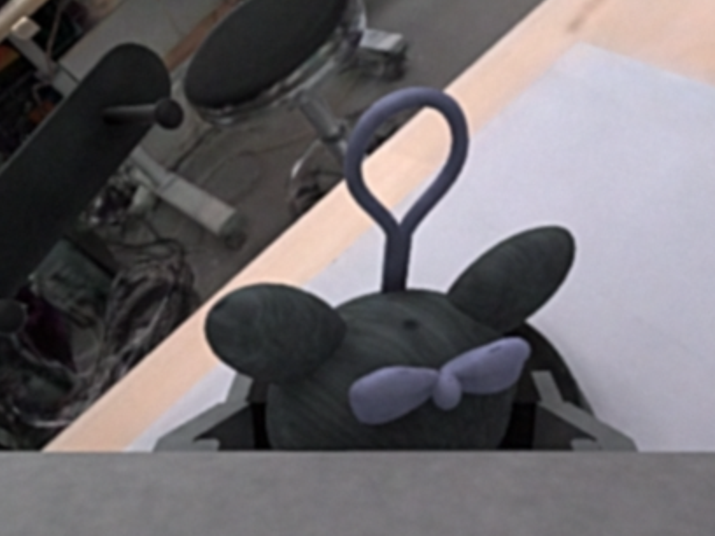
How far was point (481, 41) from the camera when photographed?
165.3 cm

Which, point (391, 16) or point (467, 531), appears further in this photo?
point (391, 16)

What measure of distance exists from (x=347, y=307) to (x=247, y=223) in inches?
60.60

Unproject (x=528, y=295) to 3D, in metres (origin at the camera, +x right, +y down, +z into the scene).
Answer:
(0.039, 0.006, 0.162)

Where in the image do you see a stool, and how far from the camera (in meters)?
(256, 84), 1.043 meters

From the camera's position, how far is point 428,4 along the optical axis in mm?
1878

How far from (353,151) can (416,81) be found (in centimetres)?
161.0

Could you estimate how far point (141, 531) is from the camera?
0.394 feet

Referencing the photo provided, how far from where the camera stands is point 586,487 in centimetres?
12.7

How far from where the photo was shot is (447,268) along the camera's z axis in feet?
1.225

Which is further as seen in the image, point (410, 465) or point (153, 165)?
point (153, 165)

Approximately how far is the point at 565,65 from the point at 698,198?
0.458 ft

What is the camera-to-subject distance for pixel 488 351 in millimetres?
146

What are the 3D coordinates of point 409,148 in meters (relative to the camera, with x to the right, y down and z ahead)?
(0.035, -0.082, 0.489)

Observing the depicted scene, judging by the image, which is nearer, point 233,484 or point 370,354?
point 233,484

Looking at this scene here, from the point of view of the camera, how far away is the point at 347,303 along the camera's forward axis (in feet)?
0.555

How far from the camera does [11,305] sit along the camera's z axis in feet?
0.562

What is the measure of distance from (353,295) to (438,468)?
266mm
